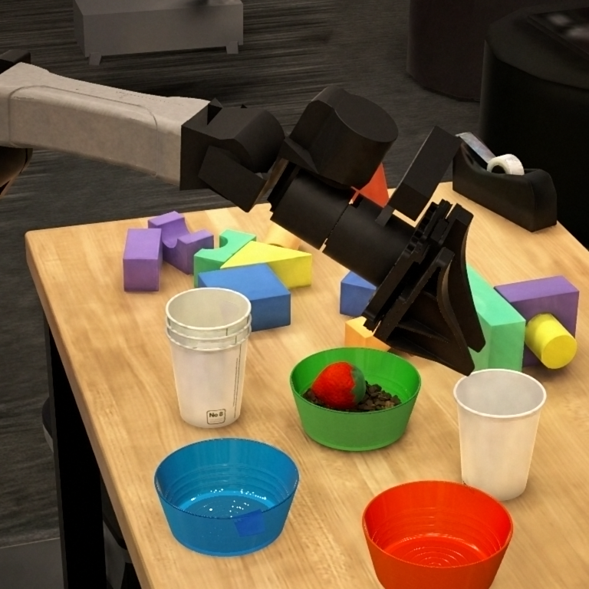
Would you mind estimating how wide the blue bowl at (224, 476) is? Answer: 0.11 m
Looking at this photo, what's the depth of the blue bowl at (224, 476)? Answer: 1.46 m
